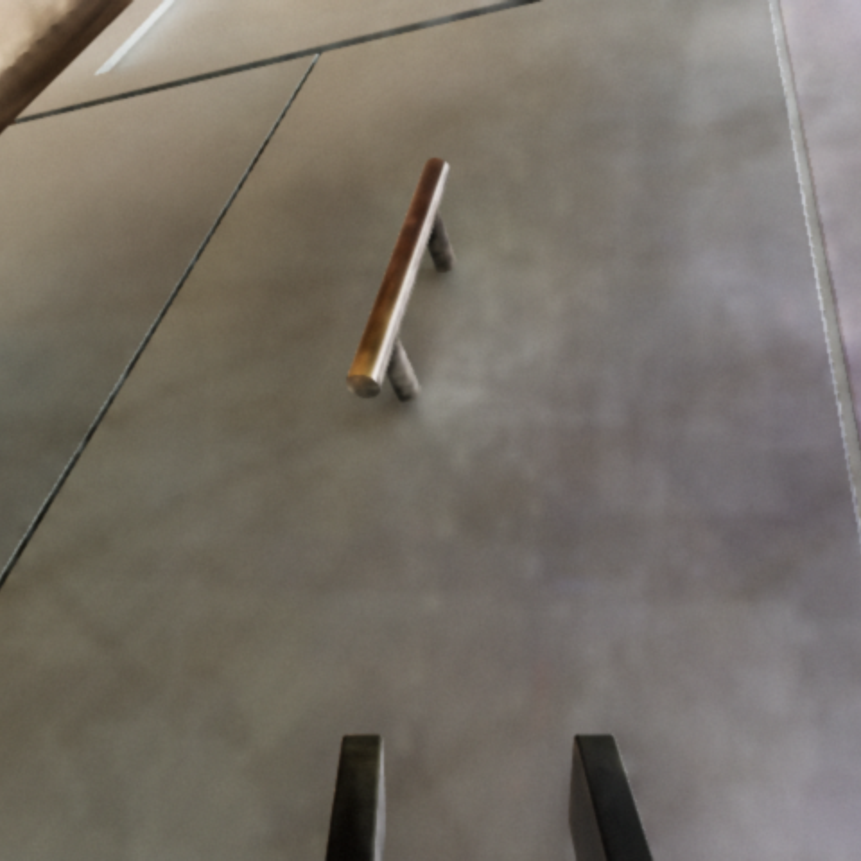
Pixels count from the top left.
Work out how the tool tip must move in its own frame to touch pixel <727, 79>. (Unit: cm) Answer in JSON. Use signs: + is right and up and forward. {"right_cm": 13.6, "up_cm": 14.6, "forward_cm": 28.8}
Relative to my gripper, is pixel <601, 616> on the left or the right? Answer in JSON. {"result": "right"}
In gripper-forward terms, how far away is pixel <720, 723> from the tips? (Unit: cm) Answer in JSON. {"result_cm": 3.7}
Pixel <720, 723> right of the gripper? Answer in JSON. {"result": true}
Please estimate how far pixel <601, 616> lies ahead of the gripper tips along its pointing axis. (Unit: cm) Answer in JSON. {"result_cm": 6.8}
